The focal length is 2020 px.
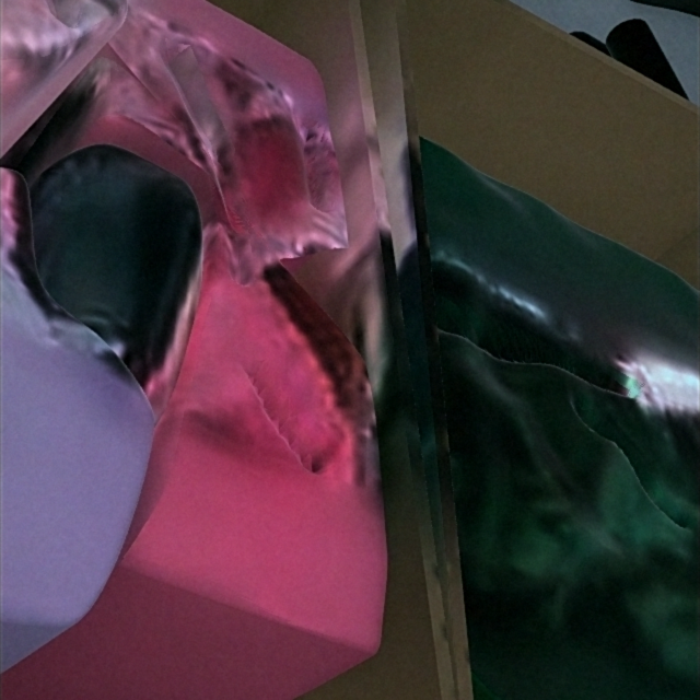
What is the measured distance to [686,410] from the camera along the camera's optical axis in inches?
28.02

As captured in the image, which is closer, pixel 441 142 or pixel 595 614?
pixel 595 614

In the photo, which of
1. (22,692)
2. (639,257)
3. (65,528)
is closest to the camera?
(65,528)

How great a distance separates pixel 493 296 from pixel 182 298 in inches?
5.95

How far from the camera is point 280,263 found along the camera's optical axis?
1.942ft

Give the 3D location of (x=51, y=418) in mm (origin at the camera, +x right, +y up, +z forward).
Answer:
(-73, -17, 495)

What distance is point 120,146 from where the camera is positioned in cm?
59.9

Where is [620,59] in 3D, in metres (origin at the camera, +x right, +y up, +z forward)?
(0.173, 0.186, 1.291)

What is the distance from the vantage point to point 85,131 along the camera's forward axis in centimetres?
59.6

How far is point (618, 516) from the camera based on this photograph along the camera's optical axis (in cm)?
66.2

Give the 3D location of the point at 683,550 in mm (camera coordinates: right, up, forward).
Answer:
(109, -66, 661)

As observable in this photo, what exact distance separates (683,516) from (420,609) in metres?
0.172

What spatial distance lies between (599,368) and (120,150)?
20.3 centimetres

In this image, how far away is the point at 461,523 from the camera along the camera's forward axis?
23.98 inches

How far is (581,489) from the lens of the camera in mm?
653

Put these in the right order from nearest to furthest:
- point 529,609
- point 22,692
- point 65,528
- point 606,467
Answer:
point 65,528 → point 22,692 → point 529,609 → point 606,467

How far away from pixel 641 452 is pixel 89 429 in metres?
0.242

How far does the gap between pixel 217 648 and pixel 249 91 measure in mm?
179

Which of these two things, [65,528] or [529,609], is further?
[529,609]

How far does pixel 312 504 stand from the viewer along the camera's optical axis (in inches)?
21.63

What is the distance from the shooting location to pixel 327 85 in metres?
0.655

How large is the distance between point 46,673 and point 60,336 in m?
0.104

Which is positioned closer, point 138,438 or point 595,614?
point 138,438
